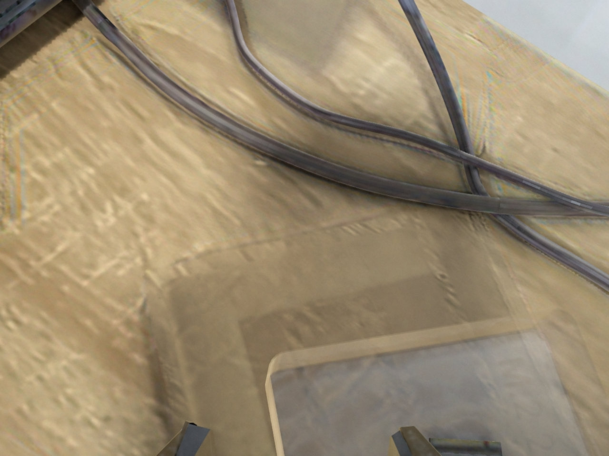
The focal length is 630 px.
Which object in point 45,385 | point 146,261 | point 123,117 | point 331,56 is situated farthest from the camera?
point 331,56

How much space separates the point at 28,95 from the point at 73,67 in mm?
19

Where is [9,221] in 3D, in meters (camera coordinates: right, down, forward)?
(-0.090, -0.002, 0.194)

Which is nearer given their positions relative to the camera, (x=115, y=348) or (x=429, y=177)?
(x=115, y=348)

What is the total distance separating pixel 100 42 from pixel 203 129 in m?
0.05

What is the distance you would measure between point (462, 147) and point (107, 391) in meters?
0.14

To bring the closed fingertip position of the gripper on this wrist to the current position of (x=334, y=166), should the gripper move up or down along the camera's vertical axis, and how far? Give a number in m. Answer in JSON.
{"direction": "up", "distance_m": 0.056}

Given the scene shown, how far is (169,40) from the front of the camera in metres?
0.24

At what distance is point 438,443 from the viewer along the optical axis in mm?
178

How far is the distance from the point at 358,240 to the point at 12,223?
0.11m

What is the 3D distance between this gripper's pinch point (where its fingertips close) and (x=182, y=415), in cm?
7.0

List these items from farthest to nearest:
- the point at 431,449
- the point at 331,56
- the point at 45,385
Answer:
the point at 331,56, the point at 45,385, the point at 431,449

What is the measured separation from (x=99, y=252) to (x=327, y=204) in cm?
7.5

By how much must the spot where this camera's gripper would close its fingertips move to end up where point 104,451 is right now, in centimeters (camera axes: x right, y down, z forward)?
(-5.2, 2.4, 5.3)

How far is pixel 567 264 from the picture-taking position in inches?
8.12

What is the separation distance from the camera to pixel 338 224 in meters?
0.21

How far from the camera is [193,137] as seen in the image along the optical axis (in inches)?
8.59

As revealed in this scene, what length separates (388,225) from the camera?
0.699 feet

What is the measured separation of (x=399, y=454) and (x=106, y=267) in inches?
4.69

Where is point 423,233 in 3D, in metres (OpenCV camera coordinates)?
(0.040, 0.002, 0.214)

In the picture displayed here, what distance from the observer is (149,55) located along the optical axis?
232mm

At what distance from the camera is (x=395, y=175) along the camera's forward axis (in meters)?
0.22

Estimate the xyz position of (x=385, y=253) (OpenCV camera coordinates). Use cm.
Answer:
(2.7, 0.9, 20.8)

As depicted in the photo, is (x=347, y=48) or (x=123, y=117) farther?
(x=347, y=48)

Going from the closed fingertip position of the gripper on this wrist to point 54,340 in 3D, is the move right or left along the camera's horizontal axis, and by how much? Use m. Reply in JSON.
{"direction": "left", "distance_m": 0.069}

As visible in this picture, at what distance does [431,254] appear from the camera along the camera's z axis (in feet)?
0.69

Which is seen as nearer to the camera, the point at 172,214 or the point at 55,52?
the point at 172,214
